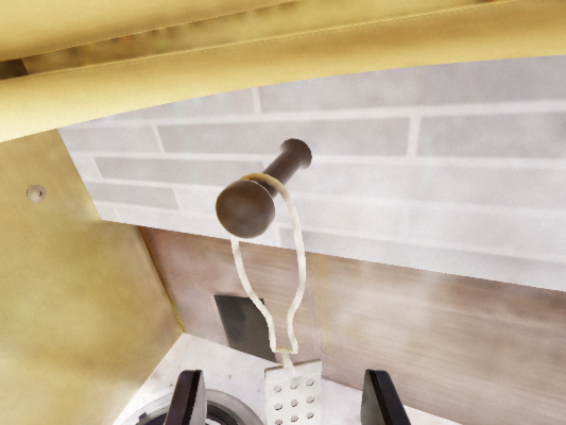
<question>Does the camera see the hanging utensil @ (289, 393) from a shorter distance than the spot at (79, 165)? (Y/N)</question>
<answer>Y</answer>
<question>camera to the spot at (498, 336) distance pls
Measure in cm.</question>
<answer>16.2 cm</answer>
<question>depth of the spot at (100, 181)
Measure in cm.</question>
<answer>18.0 cm</answer>
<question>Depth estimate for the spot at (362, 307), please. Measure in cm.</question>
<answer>18.7 cm</answer>
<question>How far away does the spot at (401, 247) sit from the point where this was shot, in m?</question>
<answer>0.127 m</answer>
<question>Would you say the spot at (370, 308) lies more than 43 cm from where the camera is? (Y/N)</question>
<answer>N</answer>
